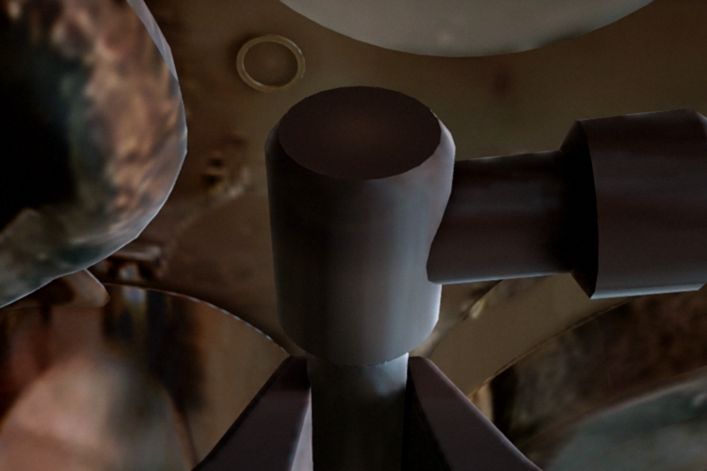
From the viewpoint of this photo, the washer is 36 centimetres away.
